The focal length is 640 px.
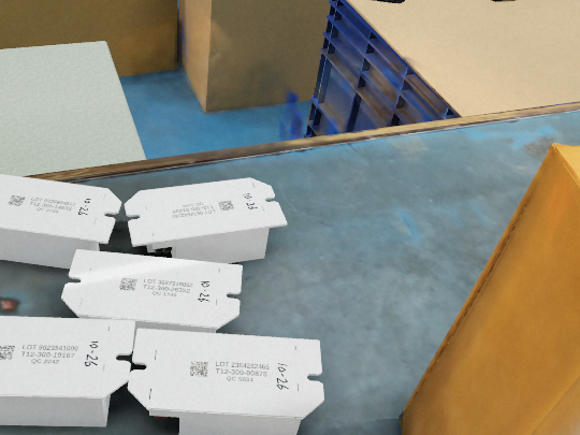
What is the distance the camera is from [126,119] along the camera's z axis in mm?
835

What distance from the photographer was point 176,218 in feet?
1.101

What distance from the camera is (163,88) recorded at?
182.3 centimetres

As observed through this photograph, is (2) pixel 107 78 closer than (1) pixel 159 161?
No

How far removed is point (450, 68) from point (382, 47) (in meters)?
0.126

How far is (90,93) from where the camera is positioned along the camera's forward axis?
865 mm

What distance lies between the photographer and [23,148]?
0.766 m

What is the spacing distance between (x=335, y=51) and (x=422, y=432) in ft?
3.030

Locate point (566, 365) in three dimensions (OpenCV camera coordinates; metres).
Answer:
(0.073, 0.040, 0.176)

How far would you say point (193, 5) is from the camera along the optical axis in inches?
65.63

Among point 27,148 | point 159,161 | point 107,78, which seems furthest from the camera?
point 107,78

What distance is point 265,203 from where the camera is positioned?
0.353 m

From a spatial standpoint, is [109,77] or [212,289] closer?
[212,289]

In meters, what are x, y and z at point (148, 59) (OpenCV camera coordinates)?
(-0.410, -0.457, 1.841)

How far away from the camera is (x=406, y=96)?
93.3 centimetres

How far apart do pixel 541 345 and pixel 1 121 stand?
0.768 meters

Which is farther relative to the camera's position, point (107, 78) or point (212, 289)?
point (107, 78)

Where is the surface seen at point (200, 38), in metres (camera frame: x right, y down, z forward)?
(-0.236, -0.469, 1.676)

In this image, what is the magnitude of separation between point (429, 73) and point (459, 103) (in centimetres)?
7.1

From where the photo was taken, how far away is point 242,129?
173.2cm

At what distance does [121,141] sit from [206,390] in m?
0.590

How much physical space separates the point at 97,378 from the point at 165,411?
33mm

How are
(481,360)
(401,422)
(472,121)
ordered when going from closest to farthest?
1. (481,360)
2. (401,422)
3. (472,121)
